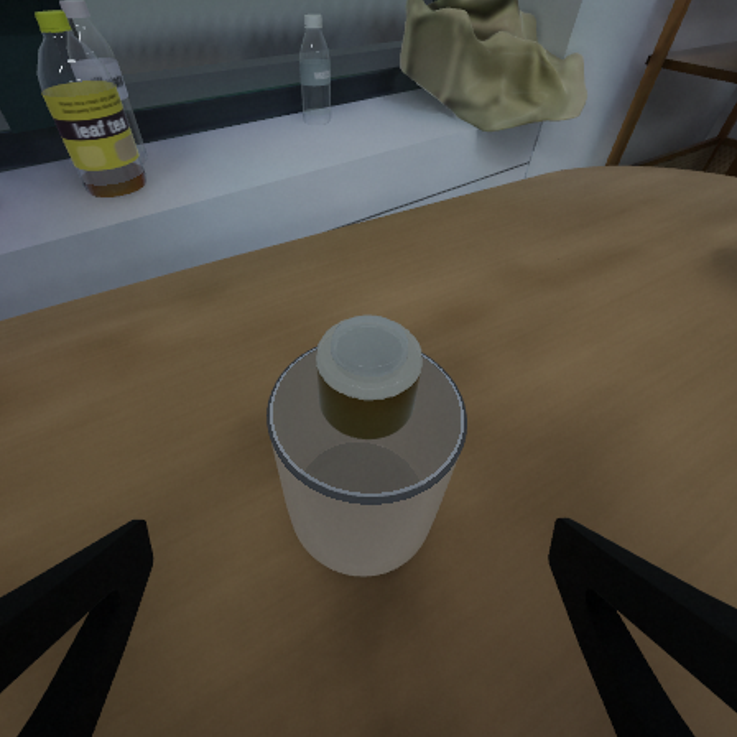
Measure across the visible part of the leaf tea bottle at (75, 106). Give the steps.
Physical size ≈ 8.5 cm
Edge pixels: (52, 117), (116, 88)
Apparent size = √((116 - 52)² + (117 - 88)²) = 70 px
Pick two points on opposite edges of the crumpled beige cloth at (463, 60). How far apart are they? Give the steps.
Physical size ≈ 27.1 cm
Edge pixels: (401, 70), (546, 49)
Apparent size = √((546 - 401)² + (70 - 49)²) = 147 px
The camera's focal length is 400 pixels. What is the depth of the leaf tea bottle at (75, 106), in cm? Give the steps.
Depth = focal length · physical size / apparent size = 400 · 8.5 / 70 = 48.6 cm
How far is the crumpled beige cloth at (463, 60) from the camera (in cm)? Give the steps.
Depth = focal length · physical size / apparent size = 400 · 27.1 / 147 = 73.7 cm
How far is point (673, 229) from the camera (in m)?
0.372
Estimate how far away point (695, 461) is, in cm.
20.3
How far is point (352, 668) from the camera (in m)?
0.145
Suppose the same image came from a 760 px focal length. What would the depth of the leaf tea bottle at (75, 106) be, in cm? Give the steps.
Depth = focal length · physical size / apparent size = 760 · 8.5 / 70 = 92.3 cm
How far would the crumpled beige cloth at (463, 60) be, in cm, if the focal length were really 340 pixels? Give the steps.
Depth = focal length · physical size / apparent size = 340 · 27.1 / 147 = 62.7 cm
